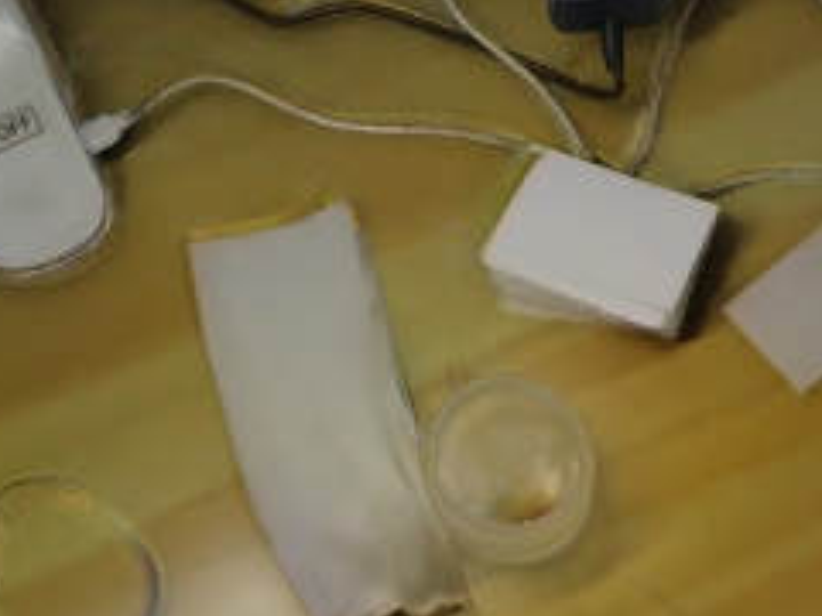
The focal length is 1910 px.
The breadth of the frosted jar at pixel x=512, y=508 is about 5.1 cm.
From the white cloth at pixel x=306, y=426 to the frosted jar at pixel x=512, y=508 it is 7.4 cm.
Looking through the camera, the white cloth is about 60.0 cm away.
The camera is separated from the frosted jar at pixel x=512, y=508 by 57.3 cm.
